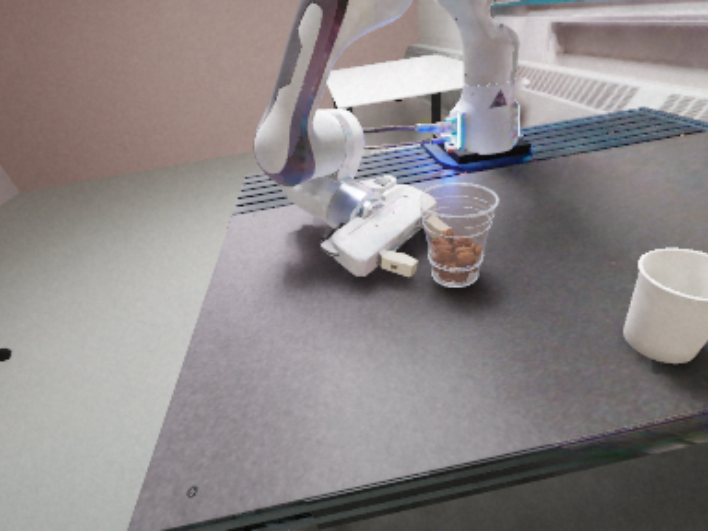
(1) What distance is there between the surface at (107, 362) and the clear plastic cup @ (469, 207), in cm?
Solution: 172.1 cm
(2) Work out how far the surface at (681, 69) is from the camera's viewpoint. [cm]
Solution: 132.7 cm
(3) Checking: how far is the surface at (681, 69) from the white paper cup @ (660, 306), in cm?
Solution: 157.6 cm
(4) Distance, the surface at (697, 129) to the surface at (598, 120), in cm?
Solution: 21.8 cm
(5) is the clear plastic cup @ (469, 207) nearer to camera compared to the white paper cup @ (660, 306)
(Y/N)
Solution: N
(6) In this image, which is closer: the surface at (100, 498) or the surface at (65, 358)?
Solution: the surface at (100, 498)
